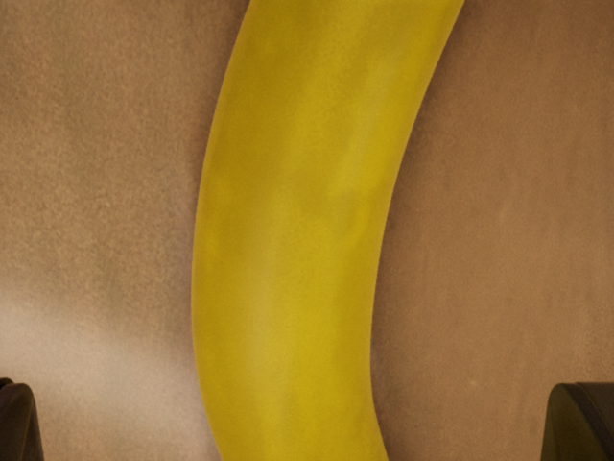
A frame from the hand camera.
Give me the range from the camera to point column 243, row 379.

11.7 cm

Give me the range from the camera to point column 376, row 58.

9.8 cm

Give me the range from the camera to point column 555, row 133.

14.0 cm

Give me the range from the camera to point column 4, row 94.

13.8 cm

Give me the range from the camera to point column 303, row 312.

11.1 cm

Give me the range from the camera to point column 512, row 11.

13.2 cm

